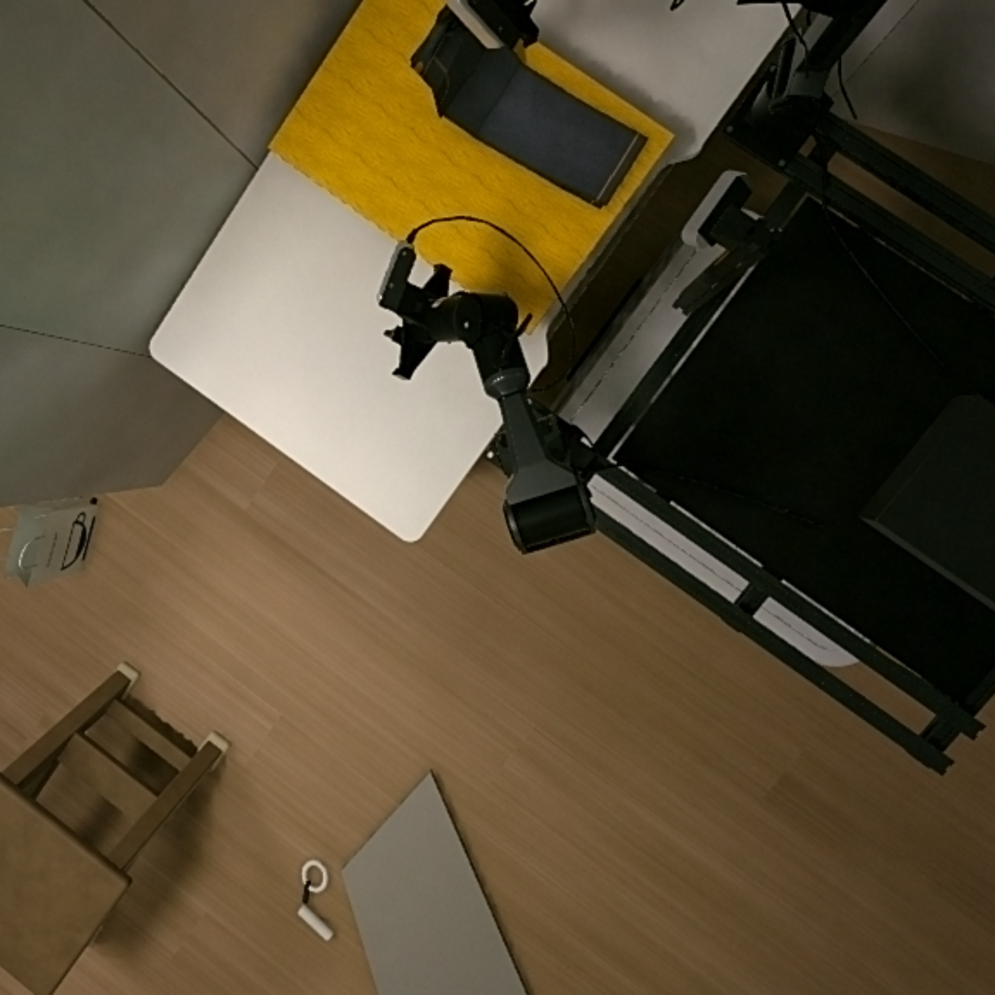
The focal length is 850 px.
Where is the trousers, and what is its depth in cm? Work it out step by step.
Position in the image: (572, 130)
Opposite edges: (497, 152), (543, 76)
Apparent size = √((543 − 497)² + (152 − 76)²) = 89 px
True size ≈ 12.9 cm
Depth = focal length × true size ÷ apparent size = 850 × 12.9 ÷ 89 = 123.2 cm
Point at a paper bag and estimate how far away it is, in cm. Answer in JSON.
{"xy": [45, 550], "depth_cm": 209.2}
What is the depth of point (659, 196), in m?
2.030
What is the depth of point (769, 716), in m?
2.075
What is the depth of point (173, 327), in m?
1.511
